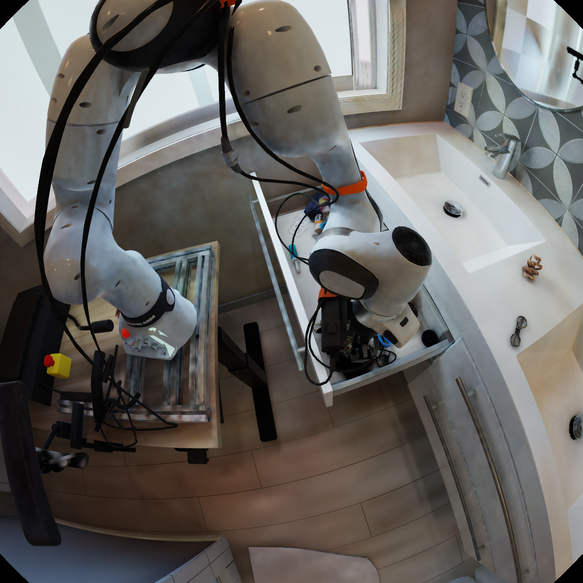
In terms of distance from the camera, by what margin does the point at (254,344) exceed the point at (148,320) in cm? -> 82.4 centimetres
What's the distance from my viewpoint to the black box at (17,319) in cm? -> 65.7 centimetres
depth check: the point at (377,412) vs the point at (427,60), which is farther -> The point at (377,412)
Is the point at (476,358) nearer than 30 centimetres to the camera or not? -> No
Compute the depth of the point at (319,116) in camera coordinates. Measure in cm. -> 22.2 centimetres
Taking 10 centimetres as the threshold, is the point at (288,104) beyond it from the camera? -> Yes
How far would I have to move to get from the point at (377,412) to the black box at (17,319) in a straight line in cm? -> 162.0 centimetres
